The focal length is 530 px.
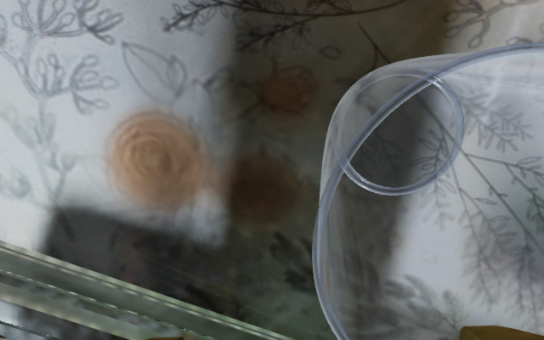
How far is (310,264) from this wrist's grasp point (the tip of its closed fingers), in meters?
0.128

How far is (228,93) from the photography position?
7.63 inches

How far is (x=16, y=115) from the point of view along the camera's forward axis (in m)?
0.194

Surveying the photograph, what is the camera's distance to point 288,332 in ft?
0.743

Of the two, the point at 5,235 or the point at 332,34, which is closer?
the point at 332,34

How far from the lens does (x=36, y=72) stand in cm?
19.0

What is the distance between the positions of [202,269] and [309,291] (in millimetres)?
45

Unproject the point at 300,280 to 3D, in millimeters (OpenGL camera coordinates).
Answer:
(12, -45, -219)

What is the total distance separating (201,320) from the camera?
24.6 cm

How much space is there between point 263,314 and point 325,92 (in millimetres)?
96

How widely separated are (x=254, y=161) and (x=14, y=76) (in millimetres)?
91

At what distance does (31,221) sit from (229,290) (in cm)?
8.2

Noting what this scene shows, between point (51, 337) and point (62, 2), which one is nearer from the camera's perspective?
point (62, 2)

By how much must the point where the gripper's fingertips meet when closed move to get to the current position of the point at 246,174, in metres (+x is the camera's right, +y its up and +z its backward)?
(-0.018, 0.030, -0.115)

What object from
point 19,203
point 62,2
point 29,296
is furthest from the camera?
point 29,296

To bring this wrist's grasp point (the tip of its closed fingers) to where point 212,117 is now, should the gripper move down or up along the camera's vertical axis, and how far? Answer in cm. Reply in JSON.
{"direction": "up", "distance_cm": 5.1}

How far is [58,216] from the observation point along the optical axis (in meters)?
0.207

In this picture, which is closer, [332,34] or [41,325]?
[332,34]

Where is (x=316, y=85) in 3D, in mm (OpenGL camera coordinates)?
(16, 31, -194)

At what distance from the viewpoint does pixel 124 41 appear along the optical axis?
0.614 feet

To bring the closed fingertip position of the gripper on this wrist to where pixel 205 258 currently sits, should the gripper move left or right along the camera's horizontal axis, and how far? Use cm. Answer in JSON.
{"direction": "left", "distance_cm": 3.5}

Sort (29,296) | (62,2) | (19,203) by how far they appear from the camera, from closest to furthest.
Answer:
(62,2)
(19,203)
(29,296)

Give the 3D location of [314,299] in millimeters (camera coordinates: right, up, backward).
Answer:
(18, -54, -222)

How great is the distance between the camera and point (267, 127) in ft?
0.650

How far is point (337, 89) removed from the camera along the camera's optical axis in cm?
19.4

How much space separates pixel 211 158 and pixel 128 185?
0.110 feet
